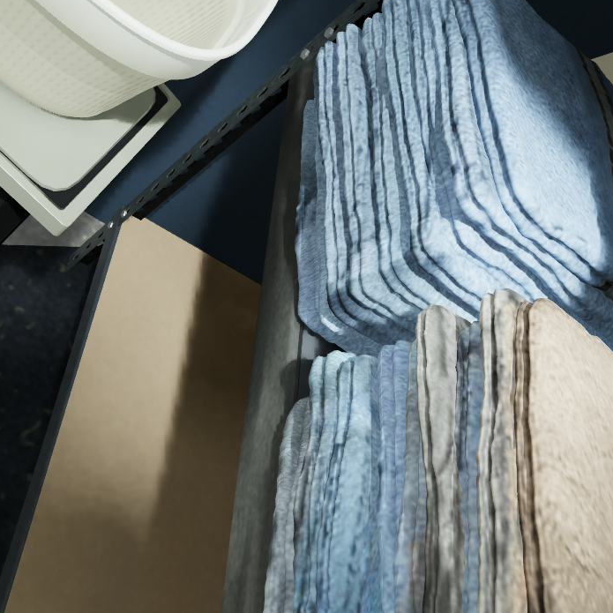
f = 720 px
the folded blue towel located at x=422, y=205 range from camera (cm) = 46.0
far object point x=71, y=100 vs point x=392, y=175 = point x=71, y=100
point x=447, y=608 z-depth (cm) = 31.1
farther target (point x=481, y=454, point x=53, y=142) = point x=53, y=142
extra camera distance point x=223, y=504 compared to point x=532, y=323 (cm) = 62.6
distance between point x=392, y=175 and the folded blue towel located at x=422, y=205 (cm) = 5.2
